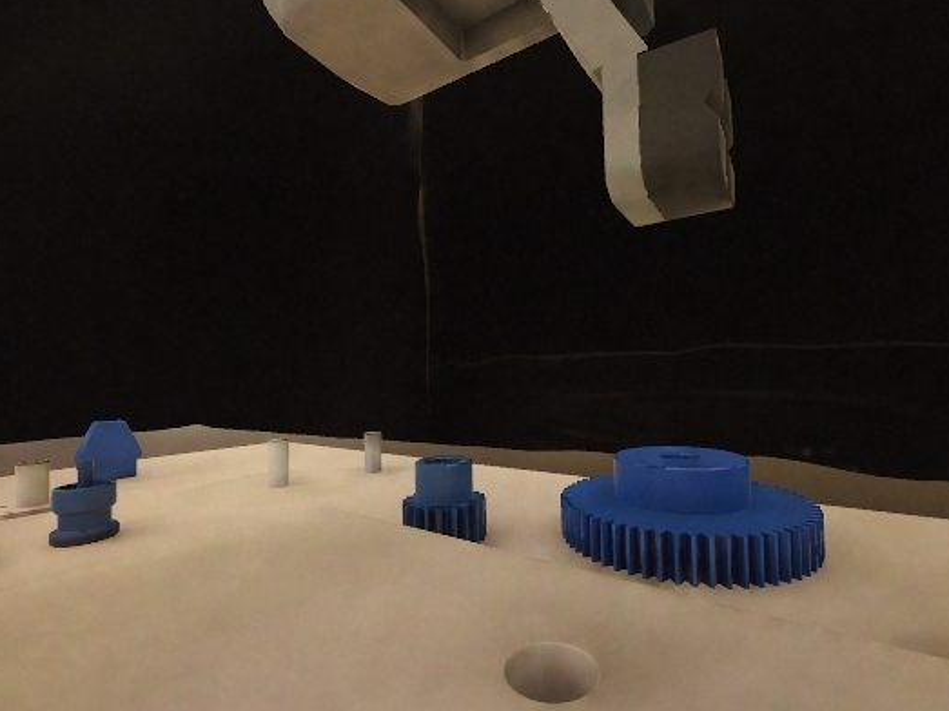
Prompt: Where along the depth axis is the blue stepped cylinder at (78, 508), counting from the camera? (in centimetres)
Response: 12.1 centimeters.

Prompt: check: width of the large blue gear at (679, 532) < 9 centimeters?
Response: Yes.

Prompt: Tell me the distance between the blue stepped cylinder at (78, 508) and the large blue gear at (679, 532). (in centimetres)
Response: 15.2 centimeters.

